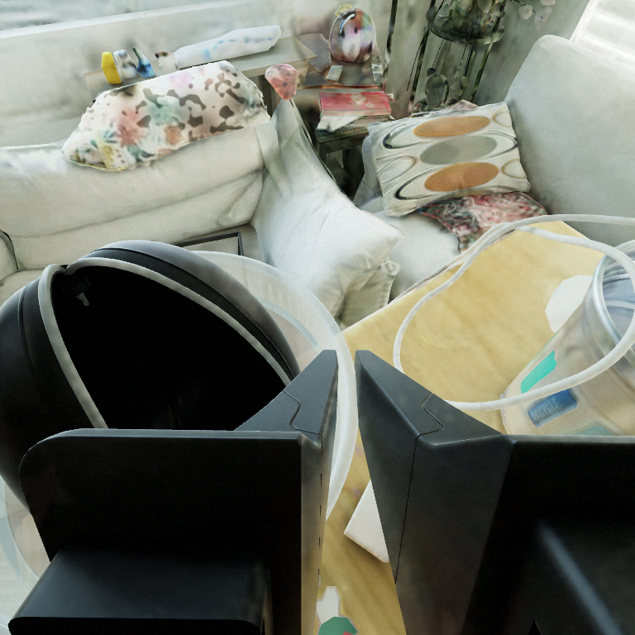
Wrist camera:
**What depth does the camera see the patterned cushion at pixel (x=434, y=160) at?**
106.0 cm.

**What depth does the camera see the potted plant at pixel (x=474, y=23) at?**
113.9 cm.

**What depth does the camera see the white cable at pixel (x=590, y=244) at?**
16.4 cm.

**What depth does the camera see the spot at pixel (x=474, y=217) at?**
105.8 cm.

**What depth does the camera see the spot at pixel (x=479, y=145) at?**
107.5 cm.

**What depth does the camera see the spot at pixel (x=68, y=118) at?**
125.4 cm.

